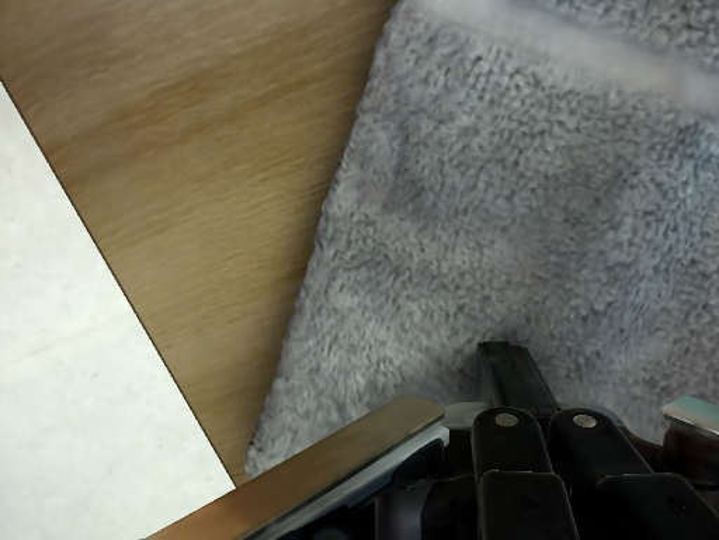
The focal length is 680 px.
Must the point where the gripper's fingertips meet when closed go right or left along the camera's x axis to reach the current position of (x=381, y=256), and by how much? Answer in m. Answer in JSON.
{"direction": "left", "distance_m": 0.029}

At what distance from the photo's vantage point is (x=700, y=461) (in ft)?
0.36

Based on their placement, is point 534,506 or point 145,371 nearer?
point 534,506

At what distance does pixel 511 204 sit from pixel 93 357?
0.96 meters

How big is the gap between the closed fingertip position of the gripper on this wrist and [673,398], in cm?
4.7

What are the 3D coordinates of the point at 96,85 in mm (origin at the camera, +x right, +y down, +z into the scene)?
(-68, -47, 175)

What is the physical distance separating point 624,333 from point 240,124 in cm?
10.9

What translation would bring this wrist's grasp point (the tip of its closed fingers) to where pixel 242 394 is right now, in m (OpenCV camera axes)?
(-0.069, 0.011, 0.034)

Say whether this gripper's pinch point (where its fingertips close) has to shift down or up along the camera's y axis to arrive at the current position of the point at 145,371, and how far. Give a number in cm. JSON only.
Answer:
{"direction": "down", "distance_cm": 12.4}

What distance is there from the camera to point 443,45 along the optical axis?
14.5 centimetres

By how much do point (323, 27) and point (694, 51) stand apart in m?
0.08

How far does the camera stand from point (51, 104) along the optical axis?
0.582 feet

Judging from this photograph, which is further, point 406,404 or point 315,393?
point 315,393

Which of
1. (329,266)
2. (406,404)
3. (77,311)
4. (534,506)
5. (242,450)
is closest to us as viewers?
(534,506)

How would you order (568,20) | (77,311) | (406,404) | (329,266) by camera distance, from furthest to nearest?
1. (77,311)
2. (329,266)
3. (568,20)
4. (406,404)

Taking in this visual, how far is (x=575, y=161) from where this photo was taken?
149 millimetres

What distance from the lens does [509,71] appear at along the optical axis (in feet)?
0.48

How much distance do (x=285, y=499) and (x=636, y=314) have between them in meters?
0.10

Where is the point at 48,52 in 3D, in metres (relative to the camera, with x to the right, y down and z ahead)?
(-0.079, -0.055, 0.173)

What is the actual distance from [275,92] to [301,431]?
0.288ft

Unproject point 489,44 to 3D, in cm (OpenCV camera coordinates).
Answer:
(2.7, -4.8, 14.4)

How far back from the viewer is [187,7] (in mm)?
168

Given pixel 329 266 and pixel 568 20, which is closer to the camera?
pixel 568 20

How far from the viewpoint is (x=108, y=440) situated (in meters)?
1.04

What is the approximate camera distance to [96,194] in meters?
0.18

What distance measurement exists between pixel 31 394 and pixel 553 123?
105.1 centimetres

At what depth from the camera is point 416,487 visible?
0.370 ft
